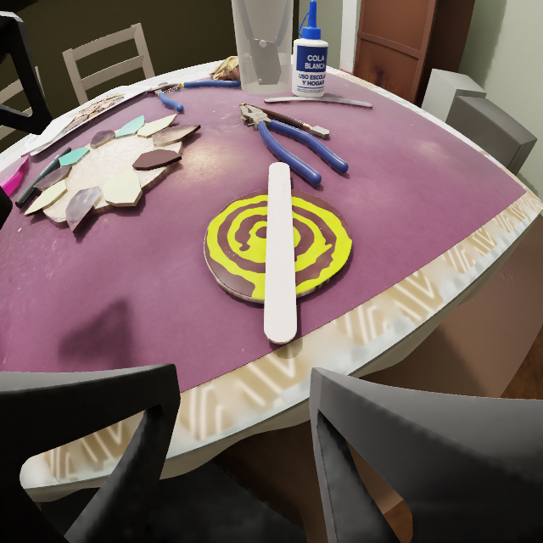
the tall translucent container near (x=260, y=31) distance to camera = 296 mm
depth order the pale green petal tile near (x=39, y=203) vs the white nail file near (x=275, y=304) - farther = the pale green petal tile
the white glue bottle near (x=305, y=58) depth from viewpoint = 325 mm
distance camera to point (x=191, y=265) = 197 mm
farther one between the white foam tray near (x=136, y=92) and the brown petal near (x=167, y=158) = the white foam tray
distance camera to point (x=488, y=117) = 841 mm
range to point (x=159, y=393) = 61 mm
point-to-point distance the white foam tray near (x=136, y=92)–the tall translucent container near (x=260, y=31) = 346 mm
